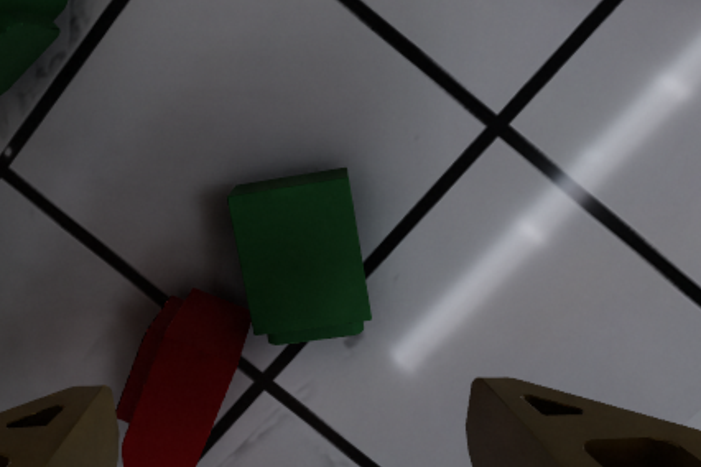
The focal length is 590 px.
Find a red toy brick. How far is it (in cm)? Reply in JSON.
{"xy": [198, 356], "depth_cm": 14.1}
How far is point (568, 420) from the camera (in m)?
0.073
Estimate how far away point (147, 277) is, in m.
0.173
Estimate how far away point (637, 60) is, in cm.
15.2
